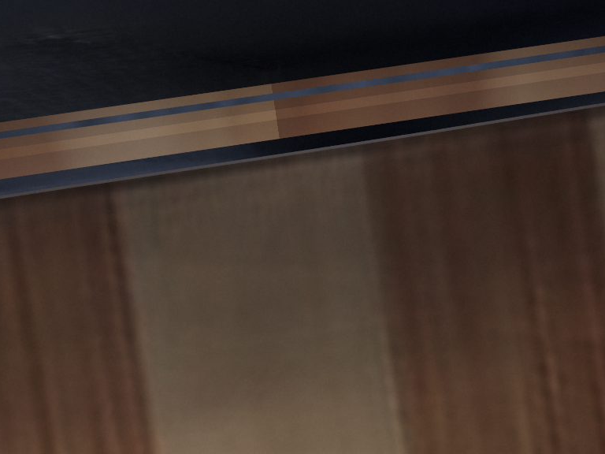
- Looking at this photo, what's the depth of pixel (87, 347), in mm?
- 117 millimeters.
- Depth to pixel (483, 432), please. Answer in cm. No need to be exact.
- It's 12 centimeters away.
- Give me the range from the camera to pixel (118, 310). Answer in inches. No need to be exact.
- Somewhere near 5 inches.
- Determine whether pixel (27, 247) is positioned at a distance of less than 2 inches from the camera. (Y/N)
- N
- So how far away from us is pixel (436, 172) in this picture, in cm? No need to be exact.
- Approximately 12 centimeters.
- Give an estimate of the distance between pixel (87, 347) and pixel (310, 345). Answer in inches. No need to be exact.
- They're about 1 inch apart.
